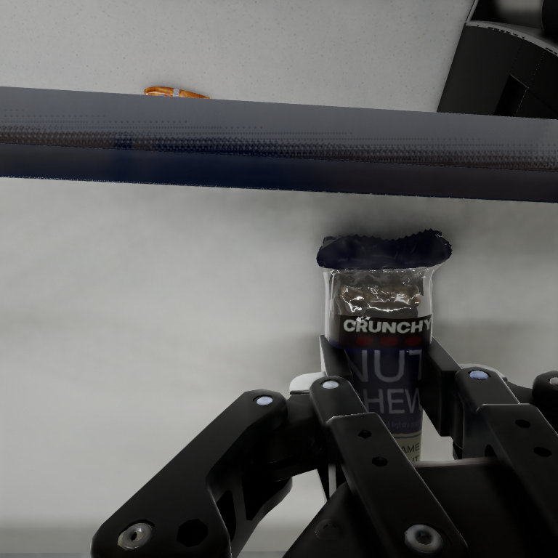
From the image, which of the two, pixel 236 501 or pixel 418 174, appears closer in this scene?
pixel 236 501

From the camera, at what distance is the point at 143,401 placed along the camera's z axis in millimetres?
211

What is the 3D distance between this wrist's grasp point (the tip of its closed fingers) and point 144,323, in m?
0.09

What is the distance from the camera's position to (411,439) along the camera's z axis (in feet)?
0.52

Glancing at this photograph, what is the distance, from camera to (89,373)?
0.640 ft

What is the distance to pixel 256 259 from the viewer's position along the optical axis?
15.5 centimetres

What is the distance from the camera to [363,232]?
14.9 centimetres

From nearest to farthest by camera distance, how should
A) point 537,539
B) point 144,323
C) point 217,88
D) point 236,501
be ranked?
point 537,539, point 236,501, point 144,323, point 217,88

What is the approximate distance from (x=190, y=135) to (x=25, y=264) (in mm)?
73

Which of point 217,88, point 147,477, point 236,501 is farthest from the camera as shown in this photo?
point 217,88

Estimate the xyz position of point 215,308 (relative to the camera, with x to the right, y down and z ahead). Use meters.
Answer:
(-0.024, 0.011, 0.171)

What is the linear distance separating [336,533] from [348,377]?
57mm

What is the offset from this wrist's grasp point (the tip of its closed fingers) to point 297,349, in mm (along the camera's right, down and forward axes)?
(-27, 1, 20)

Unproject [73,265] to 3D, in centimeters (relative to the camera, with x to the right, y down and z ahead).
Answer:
(-7.1, -0.5, 15.5)

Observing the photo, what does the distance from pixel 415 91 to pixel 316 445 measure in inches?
29.95

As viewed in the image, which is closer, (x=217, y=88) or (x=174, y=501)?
(x=174, y=501)

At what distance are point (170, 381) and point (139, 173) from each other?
10.1 cm

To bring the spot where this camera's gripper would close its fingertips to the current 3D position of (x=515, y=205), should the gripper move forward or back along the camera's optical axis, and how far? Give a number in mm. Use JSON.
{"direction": "back", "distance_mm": 25}

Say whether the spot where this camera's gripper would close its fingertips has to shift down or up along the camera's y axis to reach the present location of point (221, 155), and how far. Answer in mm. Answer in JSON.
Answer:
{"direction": "up", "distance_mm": 71}

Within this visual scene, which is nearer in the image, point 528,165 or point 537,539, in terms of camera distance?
point 537,539

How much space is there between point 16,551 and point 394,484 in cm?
38.1

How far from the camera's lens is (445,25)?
688mm

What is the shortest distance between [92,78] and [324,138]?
698 mm

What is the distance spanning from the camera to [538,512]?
71mm

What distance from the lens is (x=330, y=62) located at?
71.8 centimetres

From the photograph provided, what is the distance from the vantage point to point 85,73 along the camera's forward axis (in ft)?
2.36

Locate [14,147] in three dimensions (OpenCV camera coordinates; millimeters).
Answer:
(-86, -42, 145)
